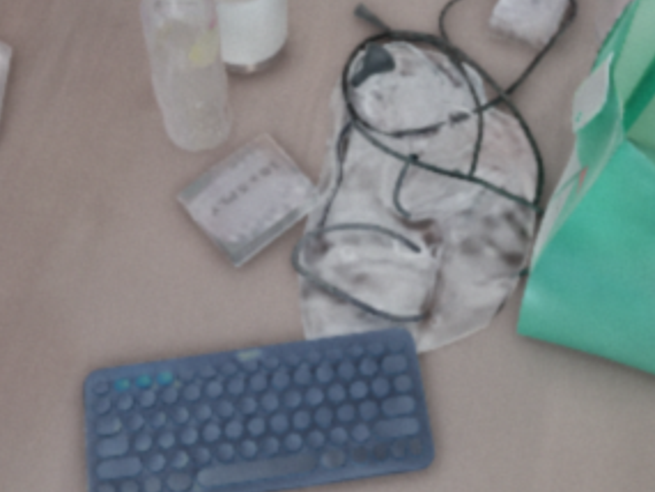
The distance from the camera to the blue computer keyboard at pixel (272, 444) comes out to 105.8 centimetres.
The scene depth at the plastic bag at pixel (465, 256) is 112.3 centimetres.
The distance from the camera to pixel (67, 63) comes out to 127.8 centimetres.
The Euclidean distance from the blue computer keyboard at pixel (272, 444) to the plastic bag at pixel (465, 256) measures 22.8 centimetres.
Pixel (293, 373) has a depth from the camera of 108.6 centimetres.
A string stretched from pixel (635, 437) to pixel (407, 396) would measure 18.5 centimetres.
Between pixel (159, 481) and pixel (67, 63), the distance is 44.5 centimetres.
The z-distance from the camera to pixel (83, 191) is 120.1 centimetres.
